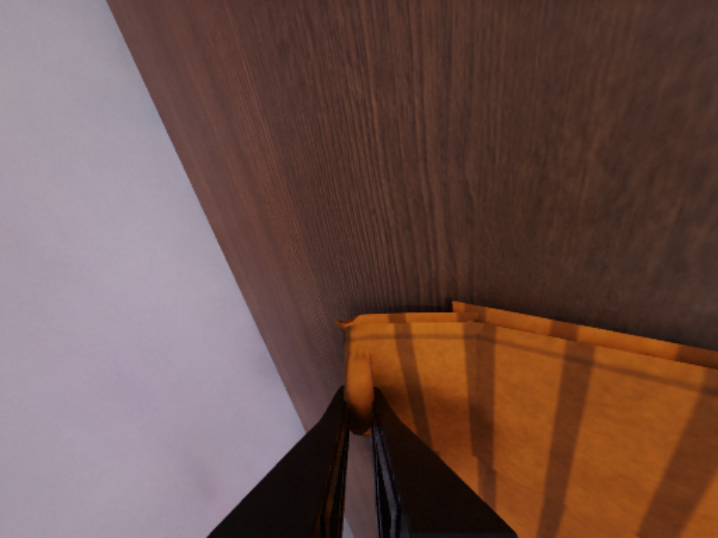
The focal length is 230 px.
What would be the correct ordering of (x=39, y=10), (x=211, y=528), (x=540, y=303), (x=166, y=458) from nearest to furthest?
1. (x=540, y=303)
2. (x=39, y=10)
3. (x=166, y=458)
4. (x=211, y=528)

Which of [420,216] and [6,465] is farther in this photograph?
[6,465]

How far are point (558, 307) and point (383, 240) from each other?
2.78 inches

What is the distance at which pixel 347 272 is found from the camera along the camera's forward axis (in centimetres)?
13.8

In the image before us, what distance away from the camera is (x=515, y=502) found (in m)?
0.119

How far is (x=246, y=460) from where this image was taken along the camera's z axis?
29.8 centimetres

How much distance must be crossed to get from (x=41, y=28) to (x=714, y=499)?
39.1 cm

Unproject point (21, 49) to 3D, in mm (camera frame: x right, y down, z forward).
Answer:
(-216, -140, 147)

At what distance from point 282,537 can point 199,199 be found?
10.26 inches

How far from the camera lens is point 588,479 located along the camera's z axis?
85 mm

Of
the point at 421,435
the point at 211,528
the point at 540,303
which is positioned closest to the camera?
the point at 540,303

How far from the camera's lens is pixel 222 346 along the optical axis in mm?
261

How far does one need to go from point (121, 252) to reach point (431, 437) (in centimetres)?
26.6

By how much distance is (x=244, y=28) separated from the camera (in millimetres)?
107

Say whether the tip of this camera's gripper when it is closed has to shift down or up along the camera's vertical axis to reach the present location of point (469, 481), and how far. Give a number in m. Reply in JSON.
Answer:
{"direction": "down", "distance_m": 0.061}

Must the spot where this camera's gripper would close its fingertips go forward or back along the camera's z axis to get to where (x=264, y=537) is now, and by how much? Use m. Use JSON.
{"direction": "back", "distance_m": 0.075}

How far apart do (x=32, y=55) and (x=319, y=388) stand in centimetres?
33.5

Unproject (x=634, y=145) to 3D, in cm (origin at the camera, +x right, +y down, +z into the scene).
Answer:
(6.5, -2.9, 5.4)

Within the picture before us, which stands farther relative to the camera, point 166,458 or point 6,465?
point 166,458

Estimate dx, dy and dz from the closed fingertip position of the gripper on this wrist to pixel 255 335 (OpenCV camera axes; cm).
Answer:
(-13.0, 2.0, 17.4)

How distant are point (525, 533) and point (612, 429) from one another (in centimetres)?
11.0

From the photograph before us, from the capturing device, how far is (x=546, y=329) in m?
0.076

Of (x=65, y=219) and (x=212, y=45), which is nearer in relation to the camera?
(x=212, y=45)

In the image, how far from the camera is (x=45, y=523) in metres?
0.175

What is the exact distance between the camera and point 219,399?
26.4 centimetres

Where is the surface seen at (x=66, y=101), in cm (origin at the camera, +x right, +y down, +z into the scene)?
(-20.7, -11.8, 16.2)

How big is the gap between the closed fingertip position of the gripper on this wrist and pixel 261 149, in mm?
149
